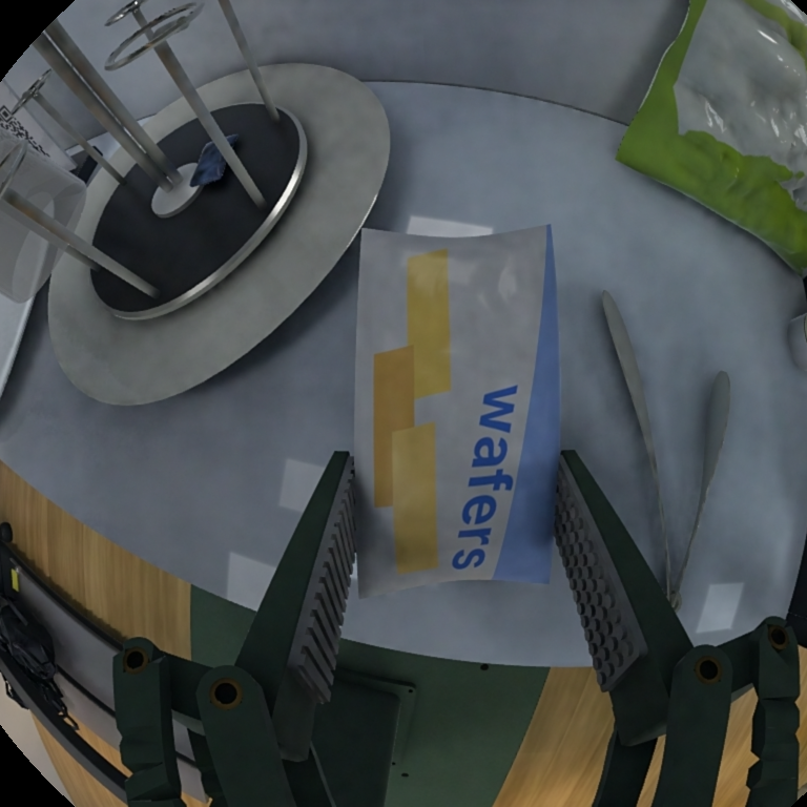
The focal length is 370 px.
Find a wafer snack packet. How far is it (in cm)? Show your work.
Location: (420, 340)
Edges: (354, 411), (560, 411)
Apparent size = 560 - 354 = 206 px
True size: about 5.9 cm
Distance = focal length * true size / apparent size = 370 * 5.9 / 206 = 10.6 cm
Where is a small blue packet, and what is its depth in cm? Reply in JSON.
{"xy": [207, 174], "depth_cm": 16.4}
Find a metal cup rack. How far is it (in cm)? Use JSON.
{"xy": [160, 235], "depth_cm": 16.7}
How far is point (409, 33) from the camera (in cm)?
16.5
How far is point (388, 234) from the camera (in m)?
0.106
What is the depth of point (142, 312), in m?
0.159
